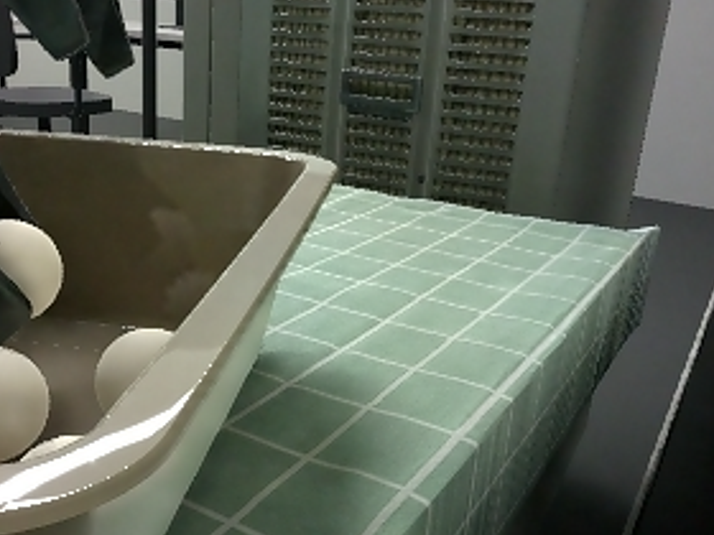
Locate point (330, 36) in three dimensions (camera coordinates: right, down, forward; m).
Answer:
(-0.032, -0.254, 0.897)

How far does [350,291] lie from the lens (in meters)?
0.479

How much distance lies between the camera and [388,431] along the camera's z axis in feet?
1.061

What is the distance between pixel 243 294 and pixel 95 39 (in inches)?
13.32

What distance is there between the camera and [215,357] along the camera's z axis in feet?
0.549

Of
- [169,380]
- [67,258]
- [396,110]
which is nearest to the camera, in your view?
[169,380]

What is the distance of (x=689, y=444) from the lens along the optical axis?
1864 mm

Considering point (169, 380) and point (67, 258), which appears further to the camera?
point (67, 258)

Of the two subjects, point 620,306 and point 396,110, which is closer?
point 620,306

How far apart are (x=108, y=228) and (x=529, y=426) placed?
0.759 feet

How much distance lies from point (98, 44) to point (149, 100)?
73.4cm

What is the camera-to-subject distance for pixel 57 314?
40.1 centimetres

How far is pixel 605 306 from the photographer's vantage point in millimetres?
551

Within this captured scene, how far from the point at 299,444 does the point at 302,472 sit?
0.020 m

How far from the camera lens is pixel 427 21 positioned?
2.778ft

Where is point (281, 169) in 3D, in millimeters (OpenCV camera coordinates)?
(-37, -47, 384)

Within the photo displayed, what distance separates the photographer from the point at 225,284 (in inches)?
8.23
